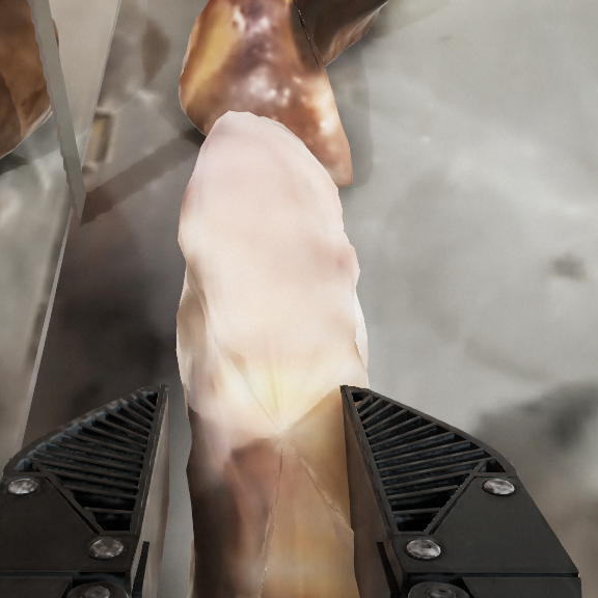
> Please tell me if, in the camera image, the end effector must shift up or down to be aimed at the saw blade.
up
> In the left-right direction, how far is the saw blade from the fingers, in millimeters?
left: 62 mm
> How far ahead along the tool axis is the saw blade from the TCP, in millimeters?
approx. 89 mm
